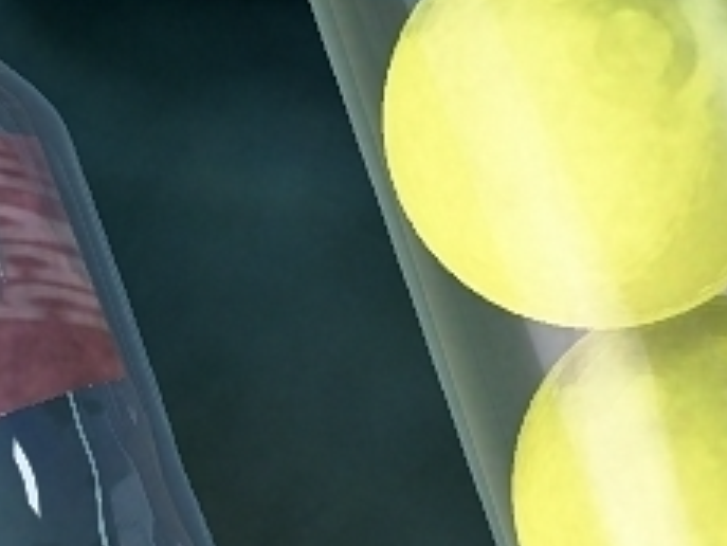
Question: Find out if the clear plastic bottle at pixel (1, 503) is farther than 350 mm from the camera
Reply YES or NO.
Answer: NO

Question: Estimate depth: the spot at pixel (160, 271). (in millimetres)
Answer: about 211 mm

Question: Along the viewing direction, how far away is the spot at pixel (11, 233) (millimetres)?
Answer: about 157 mm

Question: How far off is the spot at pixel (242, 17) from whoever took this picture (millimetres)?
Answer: about 222 mm

